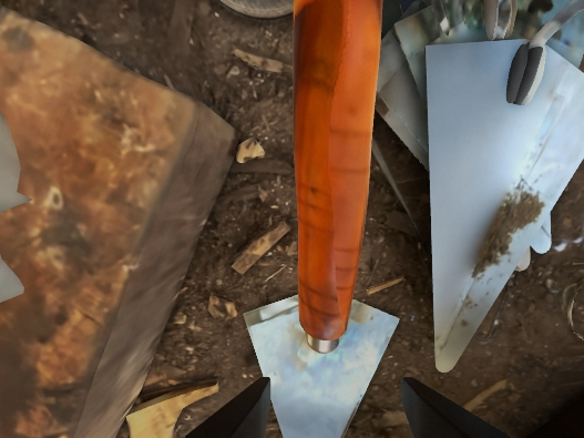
- left or right from the gripper to the spot at pixel (127, 334): Left
- the spot at pixel (127, 334) forward distance from tips along the gripper's axis: 4.0 centimeters
